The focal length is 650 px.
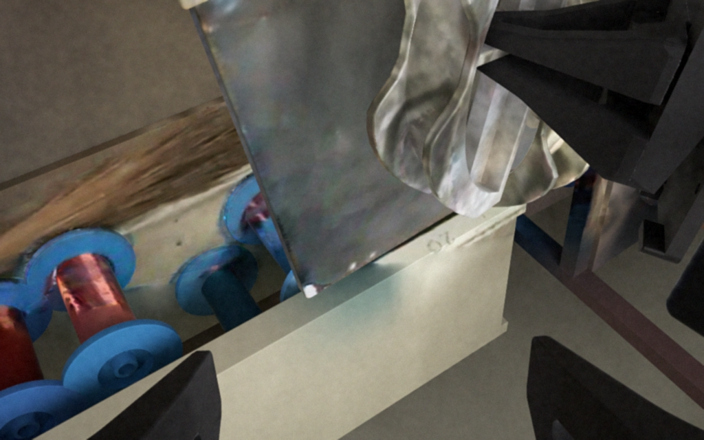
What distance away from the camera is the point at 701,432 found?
0.07m

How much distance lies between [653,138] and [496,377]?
6.257ft

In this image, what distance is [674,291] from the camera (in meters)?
0.16

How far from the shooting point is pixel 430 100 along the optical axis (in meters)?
0.24

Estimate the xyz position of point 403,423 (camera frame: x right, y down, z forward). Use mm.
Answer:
(151, 599, 1911)

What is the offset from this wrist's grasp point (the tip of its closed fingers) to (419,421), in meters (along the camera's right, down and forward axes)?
(0.194, 0.567, 1.796)

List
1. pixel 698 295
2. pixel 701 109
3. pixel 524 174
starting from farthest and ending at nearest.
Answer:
pixel 524 174, pixel 701 109, pixel 698 295

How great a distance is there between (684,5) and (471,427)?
5.974ft

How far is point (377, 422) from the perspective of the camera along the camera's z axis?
1.92m

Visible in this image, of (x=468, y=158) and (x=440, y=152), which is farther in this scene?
(x=468, y=158)

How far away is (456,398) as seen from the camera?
1963 millimetres

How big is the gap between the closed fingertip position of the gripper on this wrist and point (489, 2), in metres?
0.14

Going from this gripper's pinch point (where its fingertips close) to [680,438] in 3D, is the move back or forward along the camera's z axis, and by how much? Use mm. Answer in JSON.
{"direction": "back", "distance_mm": 44}

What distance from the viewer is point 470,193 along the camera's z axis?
0.28m

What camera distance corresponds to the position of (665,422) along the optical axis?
78mm

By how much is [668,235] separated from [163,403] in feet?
0.65

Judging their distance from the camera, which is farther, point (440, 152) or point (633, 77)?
point (440, 152)

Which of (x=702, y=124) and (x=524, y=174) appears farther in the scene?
(x=524, y=174)

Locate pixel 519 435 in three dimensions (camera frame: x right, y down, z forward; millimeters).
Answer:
(484, 623, 1873)

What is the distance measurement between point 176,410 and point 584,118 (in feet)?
0.57

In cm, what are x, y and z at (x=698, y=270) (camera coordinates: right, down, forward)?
(8.1, 1.2, 15.2)

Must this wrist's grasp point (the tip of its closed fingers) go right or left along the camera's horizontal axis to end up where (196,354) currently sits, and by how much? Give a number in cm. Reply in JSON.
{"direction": "left", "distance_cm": 3.1}

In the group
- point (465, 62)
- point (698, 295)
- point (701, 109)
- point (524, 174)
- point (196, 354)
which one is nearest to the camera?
point (196, 354)

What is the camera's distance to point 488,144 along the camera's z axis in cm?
29.8

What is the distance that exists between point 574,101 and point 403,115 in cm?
6.5

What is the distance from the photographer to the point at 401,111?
252 millimetres
